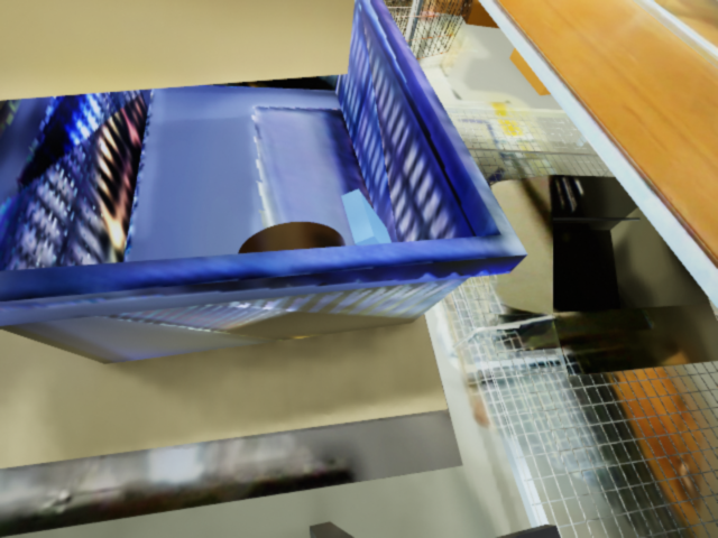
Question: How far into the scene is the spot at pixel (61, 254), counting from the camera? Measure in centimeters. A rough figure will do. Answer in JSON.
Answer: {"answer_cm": 22}

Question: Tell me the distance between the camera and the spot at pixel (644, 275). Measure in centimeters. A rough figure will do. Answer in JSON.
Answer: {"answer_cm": 110}

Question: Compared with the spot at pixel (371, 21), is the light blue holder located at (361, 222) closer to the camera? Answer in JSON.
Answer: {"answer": true}

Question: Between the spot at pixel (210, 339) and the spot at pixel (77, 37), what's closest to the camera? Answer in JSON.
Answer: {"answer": "spot at pixel (77, 37)"}

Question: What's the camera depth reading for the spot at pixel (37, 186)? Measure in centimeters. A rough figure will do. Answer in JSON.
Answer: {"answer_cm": 21}

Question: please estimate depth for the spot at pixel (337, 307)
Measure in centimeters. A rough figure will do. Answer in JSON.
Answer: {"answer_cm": 24}

